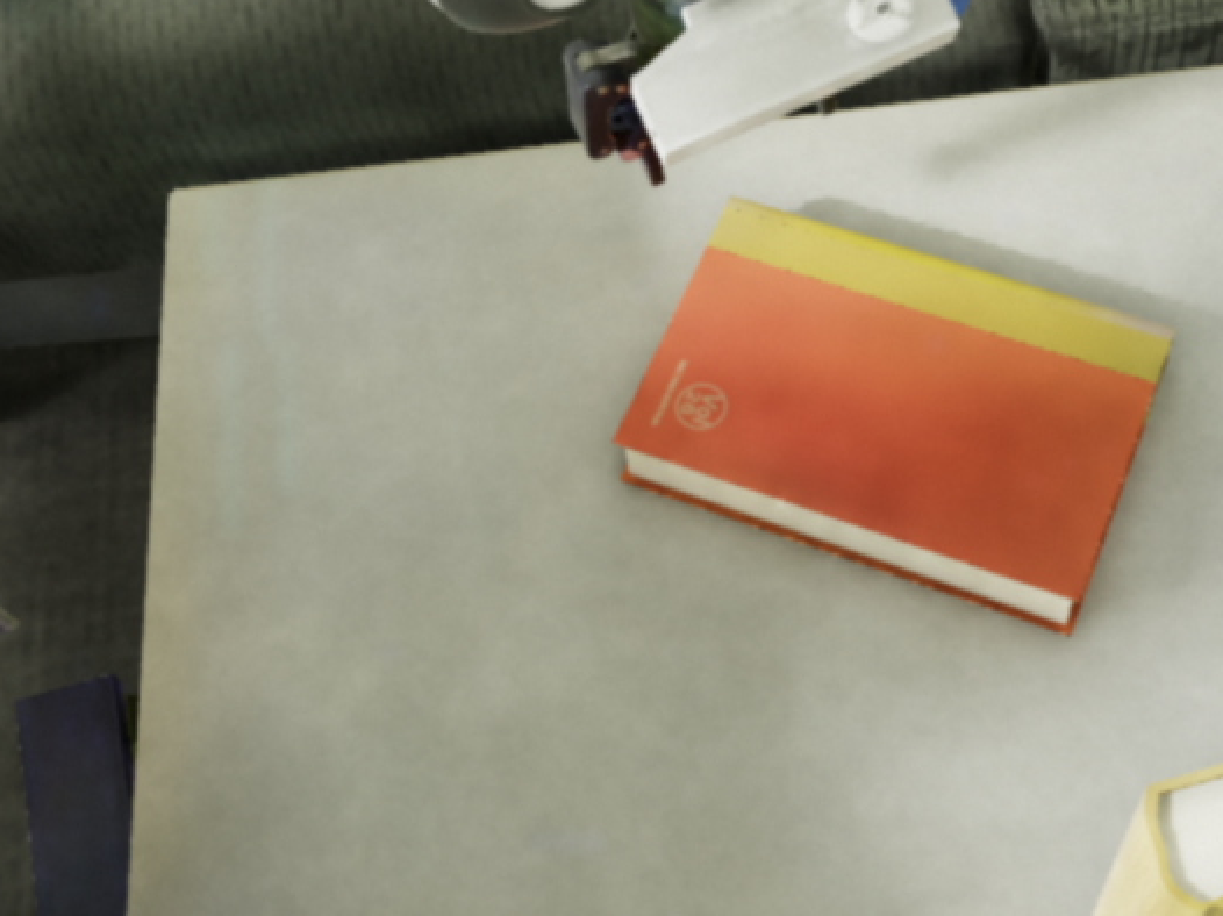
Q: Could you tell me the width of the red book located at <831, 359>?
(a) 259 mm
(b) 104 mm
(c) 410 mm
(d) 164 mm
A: d
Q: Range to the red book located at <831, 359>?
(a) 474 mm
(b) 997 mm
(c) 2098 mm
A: b
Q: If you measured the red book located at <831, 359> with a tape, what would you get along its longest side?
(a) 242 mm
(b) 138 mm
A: a
